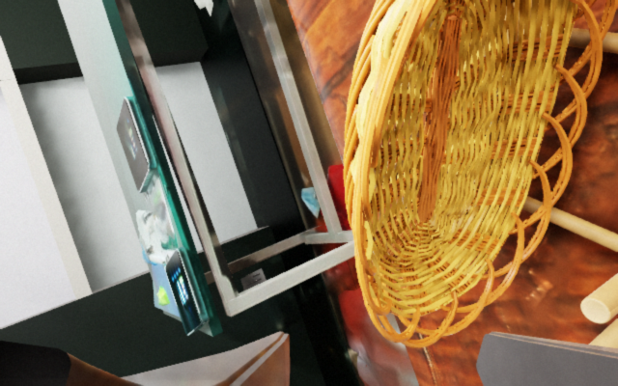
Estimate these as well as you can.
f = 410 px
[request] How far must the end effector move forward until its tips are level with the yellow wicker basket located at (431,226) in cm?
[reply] Estimated 13.0 cm.
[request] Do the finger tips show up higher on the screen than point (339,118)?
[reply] No.
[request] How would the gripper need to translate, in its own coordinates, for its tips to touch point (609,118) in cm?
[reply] Should be 13.7 cm right, 1.4 cm up and 13.5 cm forward.
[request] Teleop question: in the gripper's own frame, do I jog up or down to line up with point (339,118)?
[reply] In gripper coordinates, the vertical direction toward point (339,118) is down.
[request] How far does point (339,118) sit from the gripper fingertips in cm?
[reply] roughly 30.5 cm
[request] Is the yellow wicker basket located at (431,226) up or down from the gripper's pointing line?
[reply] For pointing at the yellow wicker basket located at (431,226), the required vertical shift in the tool frame is down.
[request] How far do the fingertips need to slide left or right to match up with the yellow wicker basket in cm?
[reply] For the yellow wicker basket: 5.2 cm right.
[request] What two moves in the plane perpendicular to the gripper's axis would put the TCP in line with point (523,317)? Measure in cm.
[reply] The sideways and vertical offset from the gripper's axis to point (523,317) is 13.2 cm right and 13.2 cm down.
